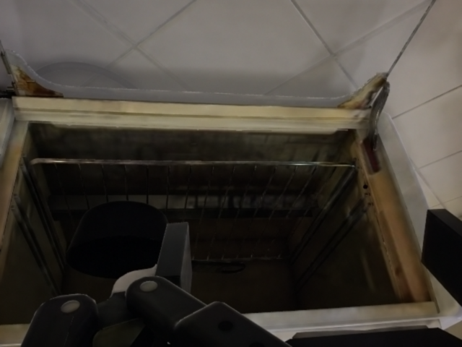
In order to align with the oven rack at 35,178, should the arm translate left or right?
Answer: left
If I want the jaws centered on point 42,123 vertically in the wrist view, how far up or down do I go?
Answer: 0.002 meters up
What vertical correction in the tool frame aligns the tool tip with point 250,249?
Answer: 0.177 meters down
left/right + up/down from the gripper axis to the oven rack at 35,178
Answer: 0.167 meters to the left, then 0.037 meters down
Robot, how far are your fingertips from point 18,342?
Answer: about 0.172 meters
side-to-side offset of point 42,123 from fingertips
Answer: 0.162 meters to the left
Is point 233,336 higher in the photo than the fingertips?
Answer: no
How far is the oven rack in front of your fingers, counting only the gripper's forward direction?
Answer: about 0.163 meters
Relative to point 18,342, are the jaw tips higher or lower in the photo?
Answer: higher
